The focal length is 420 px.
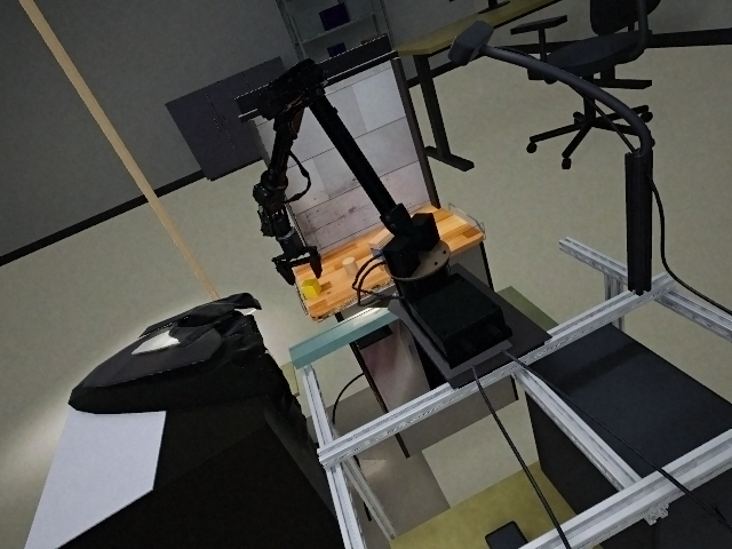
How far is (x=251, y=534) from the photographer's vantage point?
792 millimetres

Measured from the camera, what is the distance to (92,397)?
3.014 ft

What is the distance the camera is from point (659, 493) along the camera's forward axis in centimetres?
38.0

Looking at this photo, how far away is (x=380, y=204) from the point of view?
607 millimetres

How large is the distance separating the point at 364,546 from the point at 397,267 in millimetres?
340

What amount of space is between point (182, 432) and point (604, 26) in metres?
2.139

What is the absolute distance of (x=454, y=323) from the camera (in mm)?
546

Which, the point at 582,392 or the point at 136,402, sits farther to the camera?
the point at 136,402

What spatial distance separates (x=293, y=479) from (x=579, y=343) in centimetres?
55.5

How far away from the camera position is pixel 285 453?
755 mm

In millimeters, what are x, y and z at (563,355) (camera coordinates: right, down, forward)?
(301, 123, 642)

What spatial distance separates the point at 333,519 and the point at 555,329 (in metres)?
0.616

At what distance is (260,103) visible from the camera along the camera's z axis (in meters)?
0.558

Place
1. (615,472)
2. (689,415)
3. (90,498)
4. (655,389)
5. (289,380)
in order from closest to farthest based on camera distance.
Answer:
(615,472) → (689,415) → (655,389) → (90,498) → (289,380)

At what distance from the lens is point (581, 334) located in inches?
22.59

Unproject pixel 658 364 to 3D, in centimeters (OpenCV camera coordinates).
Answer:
(40.0, 12.3, 57.7)

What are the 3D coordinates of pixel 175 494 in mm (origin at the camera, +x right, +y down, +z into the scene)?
(-312, 361, 692)

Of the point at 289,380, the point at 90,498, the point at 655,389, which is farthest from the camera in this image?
the point at 289,380

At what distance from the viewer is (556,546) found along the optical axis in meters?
0.379

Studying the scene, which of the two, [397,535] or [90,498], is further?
[397,535]

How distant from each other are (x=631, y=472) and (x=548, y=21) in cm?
197.5

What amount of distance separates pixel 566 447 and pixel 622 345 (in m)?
0.172
